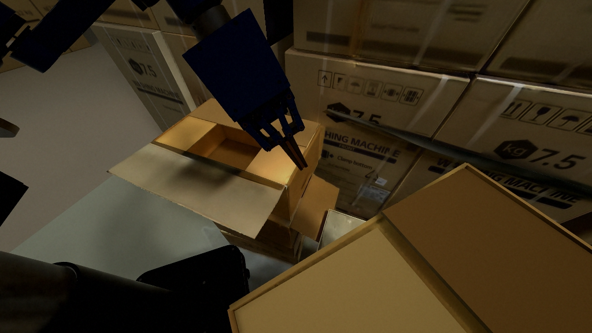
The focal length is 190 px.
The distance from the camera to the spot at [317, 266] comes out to 6 inches.
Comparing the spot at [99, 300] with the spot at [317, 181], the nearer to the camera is the spot at [99, 300].
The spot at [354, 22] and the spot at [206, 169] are 26 inches apart.
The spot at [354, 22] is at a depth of 23 inches.
